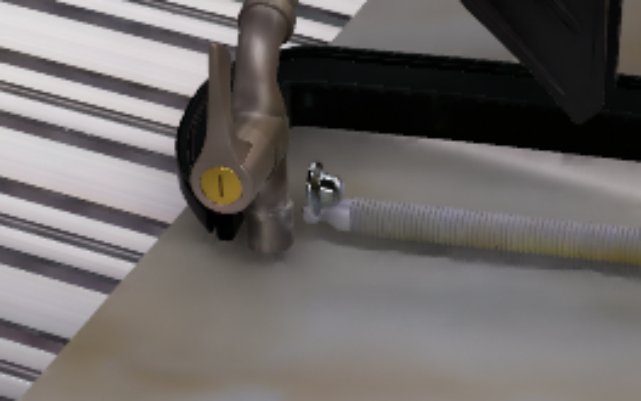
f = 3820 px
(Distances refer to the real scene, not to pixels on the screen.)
d(the spot at pixel (392, 127), the spot at pixel (117, 23)): 0.5ft
the spot at pixel (3, 336)–the spot at pixel (377, 268) distance: 0.5ft
camera range to the spot at pixel (1, 52): 5.4ft
the spot at pixel (392, 127) depth value: 5.2ft
the spot at pixel (377, 268) depth estimate: 5.0ft
the spot at pixel (3, 336) depth (from camera): 5.0ft
the spot at pixel (343, 217) z distance from camera: 4.9ft
the spot at pixel (117, 23) distance from lens: 5.5ft
